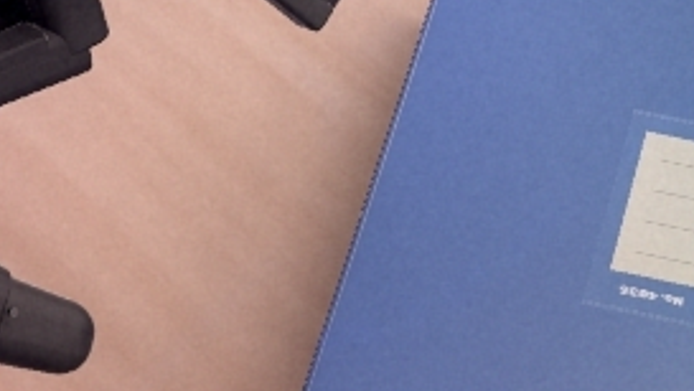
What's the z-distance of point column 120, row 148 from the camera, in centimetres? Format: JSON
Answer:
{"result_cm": 108.9}
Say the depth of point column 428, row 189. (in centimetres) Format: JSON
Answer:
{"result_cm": 103.4}
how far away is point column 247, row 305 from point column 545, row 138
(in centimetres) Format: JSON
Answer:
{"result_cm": 9.6}
